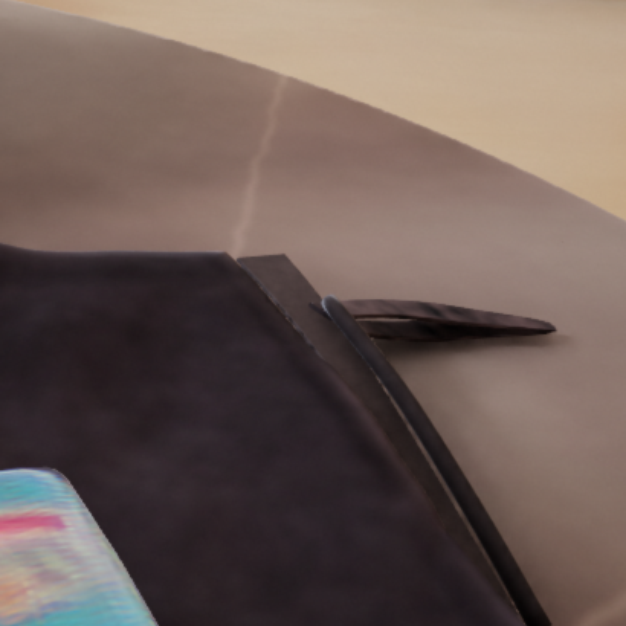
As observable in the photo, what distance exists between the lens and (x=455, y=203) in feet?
1.029

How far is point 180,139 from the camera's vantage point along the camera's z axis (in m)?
0.316

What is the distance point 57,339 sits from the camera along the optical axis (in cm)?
20.3

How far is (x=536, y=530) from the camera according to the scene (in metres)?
0.205

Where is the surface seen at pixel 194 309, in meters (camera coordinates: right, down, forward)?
(-0.021, -0.001, 0.220)

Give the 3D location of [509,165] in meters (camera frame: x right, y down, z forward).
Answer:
(0.052, -0.039, 0.342)

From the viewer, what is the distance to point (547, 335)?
0.264m

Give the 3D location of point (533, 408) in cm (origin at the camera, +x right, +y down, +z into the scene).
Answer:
(4.1, 1.8, 23.8)

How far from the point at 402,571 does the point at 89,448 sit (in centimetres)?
5.2

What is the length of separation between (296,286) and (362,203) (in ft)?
0.246

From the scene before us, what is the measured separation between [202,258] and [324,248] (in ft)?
0.164

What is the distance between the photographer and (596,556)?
0.202 metres

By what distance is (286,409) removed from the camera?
0.200 meters

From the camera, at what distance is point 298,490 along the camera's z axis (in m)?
0.185

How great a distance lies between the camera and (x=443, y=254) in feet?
0.944
